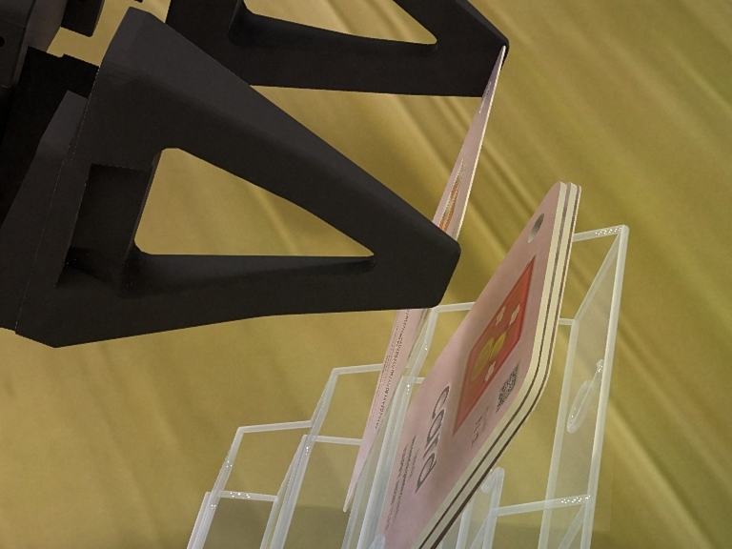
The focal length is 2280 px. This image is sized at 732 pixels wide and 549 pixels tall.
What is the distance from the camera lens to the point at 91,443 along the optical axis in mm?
616

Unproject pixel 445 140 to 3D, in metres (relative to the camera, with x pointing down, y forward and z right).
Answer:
(-0.044, 0.741, 0.026)

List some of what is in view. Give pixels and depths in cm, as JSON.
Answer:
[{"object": "pink card flash card", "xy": [510, 347], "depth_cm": 47.6}]

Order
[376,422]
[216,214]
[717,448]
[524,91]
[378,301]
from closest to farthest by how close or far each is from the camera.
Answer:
[378,301]
[376,422]
[717,448]
[216,214]
[524,91]

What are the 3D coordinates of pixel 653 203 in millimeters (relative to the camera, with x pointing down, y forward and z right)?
(-22, 707, 89)

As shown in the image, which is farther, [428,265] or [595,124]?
[595,124]

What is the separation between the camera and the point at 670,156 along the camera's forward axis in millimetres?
729

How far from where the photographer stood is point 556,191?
50.7 cm

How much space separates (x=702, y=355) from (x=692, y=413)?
27 mm

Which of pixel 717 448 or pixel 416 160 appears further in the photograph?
pixel 416 160

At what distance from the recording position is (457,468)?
471mm

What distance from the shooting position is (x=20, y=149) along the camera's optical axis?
1.483ft

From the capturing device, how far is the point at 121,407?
0.629m

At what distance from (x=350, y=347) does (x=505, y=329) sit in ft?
0.537

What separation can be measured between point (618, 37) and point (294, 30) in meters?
0.303

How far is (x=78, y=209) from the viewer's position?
1.353 ft

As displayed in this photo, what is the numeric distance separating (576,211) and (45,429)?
0.623 feet

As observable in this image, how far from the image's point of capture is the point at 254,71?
20.05 inches
